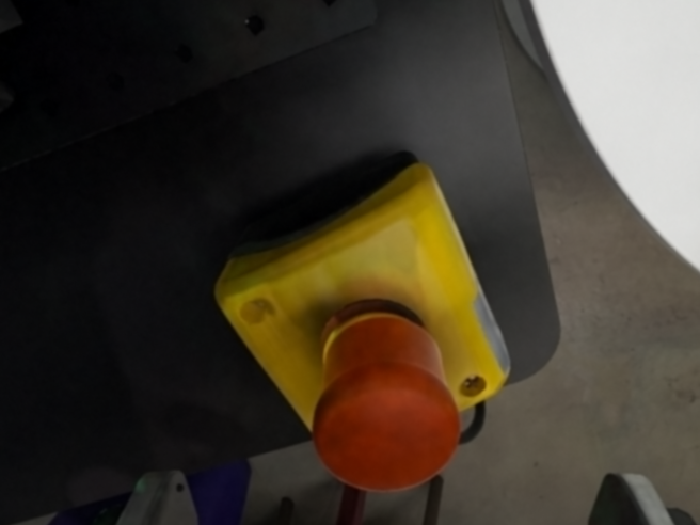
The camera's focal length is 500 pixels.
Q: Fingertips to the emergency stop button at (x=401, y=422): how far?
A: 0.3 in
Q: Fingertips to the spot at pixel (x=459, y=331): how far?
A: 2.2 in
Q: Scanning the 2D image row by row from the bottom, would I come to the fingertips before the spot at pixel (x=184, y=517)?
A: no
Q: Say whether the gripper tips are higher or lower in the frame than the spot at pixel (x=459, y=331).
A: lower
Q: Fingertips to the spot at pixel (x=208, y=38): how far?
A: 5.6 in
